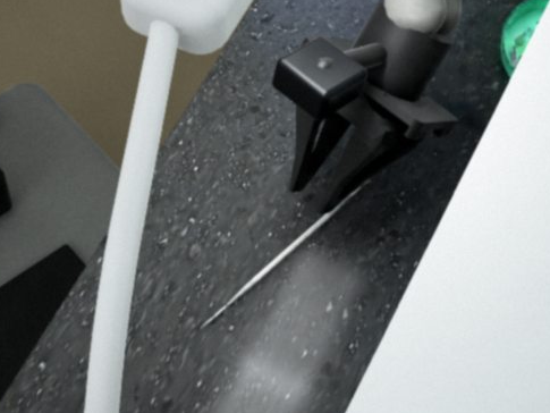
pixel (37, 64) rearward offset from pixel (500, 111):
143.6 cm
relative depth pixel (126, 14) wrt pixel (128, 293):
7.9 cm
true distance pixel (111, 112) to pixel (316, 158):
122.7 cm
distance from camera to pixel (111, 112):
208.6 cm
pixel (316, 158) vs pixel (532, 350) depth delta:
27.6 cm
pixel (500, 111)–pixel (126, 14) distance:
22.0 cm
